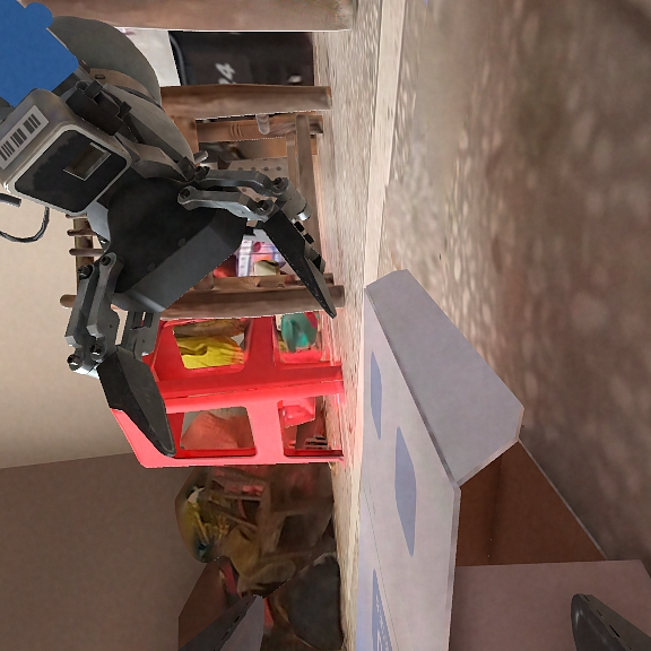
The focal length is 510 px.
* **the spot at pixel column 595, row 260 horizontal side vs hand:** Right
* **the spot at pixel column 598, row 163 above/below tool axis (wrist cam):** Up: 3 in
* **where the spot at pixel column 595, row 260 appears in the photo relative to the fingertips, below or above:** Above
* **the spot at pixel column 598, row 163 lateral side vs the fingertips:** Right
